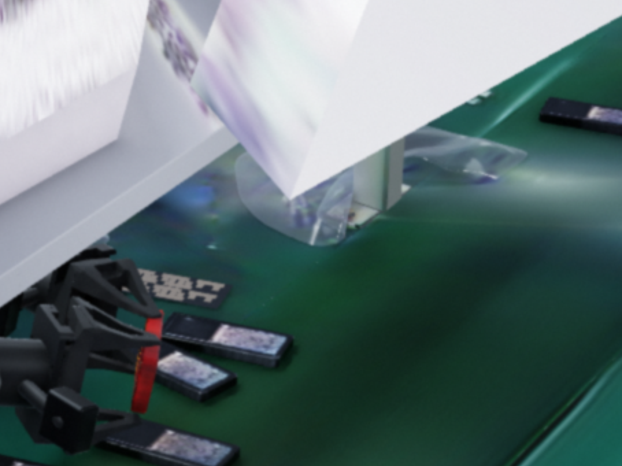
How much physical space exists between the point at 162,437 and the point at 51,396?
29.6 cm

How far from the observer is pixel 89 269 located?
2568 millimetres

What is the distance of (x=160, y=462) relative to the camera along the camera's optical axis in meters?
2.616

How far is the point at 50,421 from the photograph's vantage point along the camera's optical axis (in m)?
2.365

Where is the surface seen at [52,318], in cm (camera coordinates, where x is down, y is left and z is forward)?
(7.1, 21.4, 242.5)

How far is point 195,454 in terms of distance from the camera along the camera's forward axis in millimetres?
2619

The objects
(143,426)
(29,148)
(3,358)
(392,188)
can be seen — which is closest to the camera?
(29,148)

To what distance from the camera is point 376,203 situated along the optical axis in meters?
3.103

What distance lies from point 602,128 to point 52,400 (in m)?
1.139

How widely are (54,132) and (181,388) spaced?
0.871 m

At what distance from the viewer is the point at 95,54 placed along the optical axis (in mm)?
1951

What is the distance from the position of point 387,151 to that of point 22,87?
120.1 centimetres

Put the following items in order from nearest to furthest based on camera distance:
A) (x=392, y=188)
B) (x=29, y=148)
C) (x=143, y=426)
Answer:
(x=29, y=148), (x=143, y=426), (x=392, y=188)

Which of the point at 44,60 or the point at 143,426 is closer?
the point at 44,60

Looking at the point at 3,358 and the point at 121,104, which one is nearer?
the point at 121,104

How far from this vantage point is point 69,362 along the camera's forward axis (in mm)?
2412

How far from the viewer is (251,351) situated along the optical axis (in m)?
2.799

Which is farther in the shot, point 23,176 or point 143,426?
point 143,426

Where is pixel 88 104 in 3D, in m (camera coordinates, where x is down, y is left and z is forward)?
(-0.084, 0.145, 1.914)

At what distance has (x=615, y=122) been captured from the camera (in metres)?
3.333

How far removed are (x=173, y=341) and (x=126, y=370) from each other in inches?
9.66

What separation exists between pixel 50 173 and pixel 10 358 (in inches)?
20.23

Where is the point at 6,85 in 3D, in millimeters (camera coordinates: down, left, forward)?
(-95, 197, 1897)
